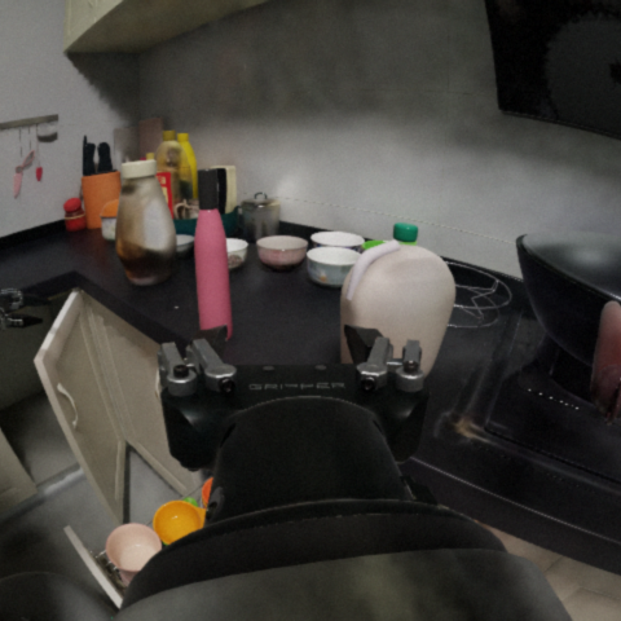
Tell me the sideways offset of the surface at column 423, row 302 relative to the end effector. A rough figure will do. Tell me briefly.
Close to 15 centimeters to the right.
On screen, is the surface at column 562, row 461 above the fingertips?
No.
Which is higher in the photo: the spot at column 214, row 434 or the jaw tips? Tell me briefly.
In the photo, the jaw tips appear higher than the spot at column 214, row 434.
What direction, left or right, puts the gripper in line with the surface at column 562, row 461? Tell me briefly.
Should be right.
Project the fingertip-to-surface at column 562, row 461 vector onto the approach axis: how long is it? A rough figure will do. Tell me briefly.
Looks like 1 centimeter.
